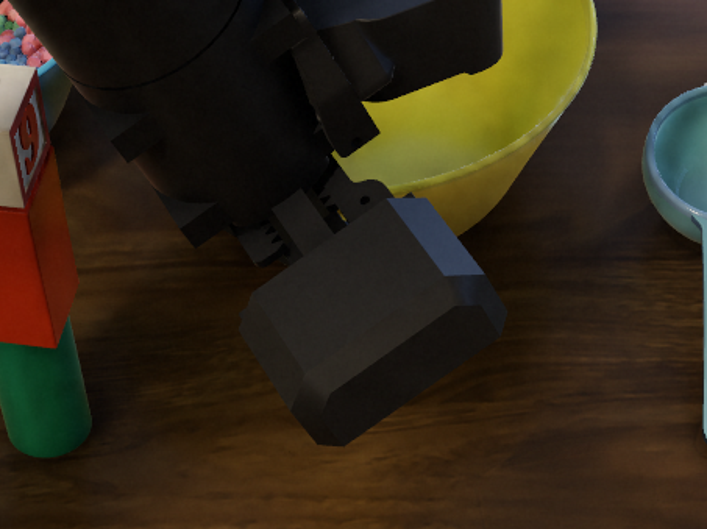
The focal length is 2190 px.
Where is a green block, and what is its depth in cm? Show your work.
Location: (27, 376)
Edge pixels: (0, 404), (83, 381)
Size in pixels = √((83 - 0)² + (404 - 381)²) = 86 px
Real size ≈ 2.8 cm
Distance from the camera = focal length · real size / size in pixels = 2190 · 2.8 / 86 = 71.3 cm
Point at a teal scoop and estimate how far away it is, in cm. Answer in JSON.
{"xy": [706, 149], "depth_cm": 79.2}
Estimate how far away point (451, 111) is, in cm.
82.8
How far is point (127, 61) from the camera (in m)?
0.547
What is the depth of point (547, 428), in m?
0.726
